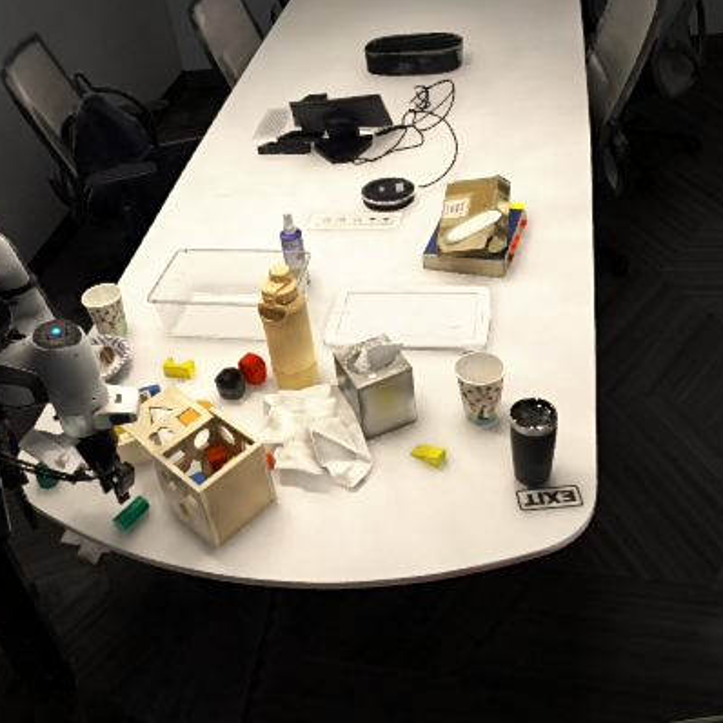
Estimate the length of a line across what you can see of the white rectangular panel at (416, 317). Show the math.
Actual span: about 33.9 cm
Edges: (328, 315), (490, 319)
Apparent span = sqrt((490 - 328)^2 + (319 - 315)^2) = 162 px
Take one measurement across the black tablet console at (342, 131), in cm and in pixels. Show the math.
Actual span: about 18.8 cm
Edges: (339, 98), (346, 163)
Apparent span = sqrt((346 - 339)^2 + (163 - 98)^2) = 65 px
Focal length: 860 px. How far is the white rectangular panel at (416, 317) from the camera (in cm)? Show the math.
Distance from the camera = focal length * actual span / apparent span = 860 * 33.9 / 162 = 180.0 cm
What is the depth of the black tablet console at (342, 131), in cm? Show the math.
Distance from the camera = focal length * actual span / apparent span = 860 * 18.8 / 65 = 248.7 cm
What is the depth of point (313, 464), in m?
1.492
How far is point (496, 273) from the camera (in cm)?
189.6
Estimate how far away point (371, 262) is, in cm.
203.5
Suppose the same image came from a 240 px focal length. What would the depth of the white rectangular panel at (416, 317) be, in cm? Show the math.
Distance from the camera = focal length * actual span / apparent span = 240 * 33.9 / 162 = 50.2 cm
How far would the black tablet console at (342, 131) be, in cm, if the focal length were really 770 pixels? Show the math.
Distance from the camera = focal length * actual span / apparent span = 770 * 18.8 / 65 = 222.7 cm
